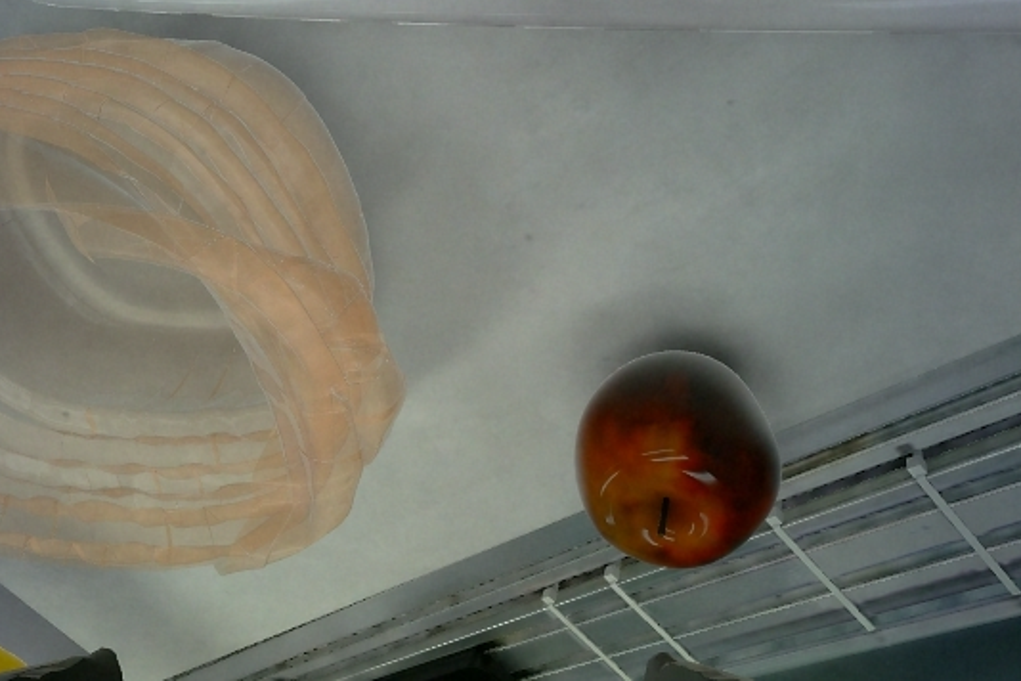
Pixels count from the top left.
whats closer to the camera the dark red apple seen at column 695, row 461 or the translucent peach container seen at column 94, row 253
translucent peach container
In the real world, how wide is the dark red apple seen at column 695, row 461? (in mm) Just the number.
74
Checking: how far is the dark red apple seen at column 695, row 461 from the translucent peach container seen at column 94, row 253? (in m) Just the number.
0.20
